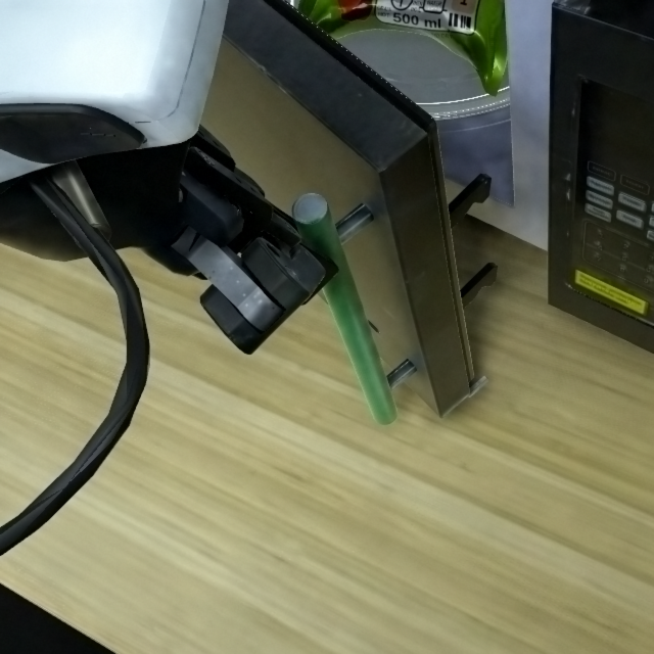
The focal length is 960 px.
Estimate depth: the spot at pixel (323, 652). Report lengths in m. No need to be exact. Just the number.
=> 0.52
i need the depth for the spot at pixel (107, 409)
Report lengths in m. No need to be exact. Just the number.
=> 0.61
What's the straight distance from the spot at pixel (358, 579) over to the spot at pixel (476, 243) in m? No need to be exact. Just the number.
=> 0.23
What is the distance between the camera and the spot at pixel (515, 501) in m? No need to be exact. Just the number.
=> 0.53
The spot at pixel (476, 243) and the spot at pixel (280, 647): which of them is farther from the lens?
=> spot at pixel (476, 243)
